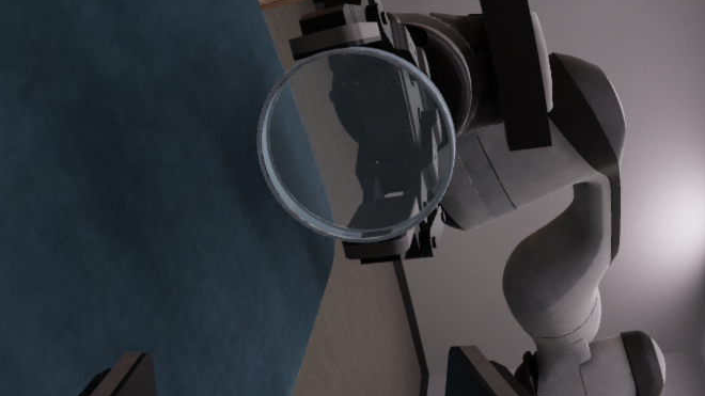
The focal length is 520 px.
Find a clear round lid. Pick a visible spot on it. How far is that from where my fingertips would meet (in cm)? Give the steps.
Where the fingertips would meet: pixel (300, 373), depth ≈ 15.1 cm
Clear round lid: pixel (367, 154), depth ≈ 14.8 cm
Ahead = object depth − fingertip depth = 14.8 − 15.1 = -0.3 cm
Right of the fingertips ≈ 2.0 cm
Down from the fingertips ≈ -6.5 cm
Total distance = √(ahead² + right² + down²) = √((-0.3)² + 2.0² + (-6.5)²) = 6.8 cm
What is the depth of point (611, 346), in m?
0.560
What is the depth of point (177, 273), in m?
0.355
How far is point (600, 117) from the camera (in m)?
0.304
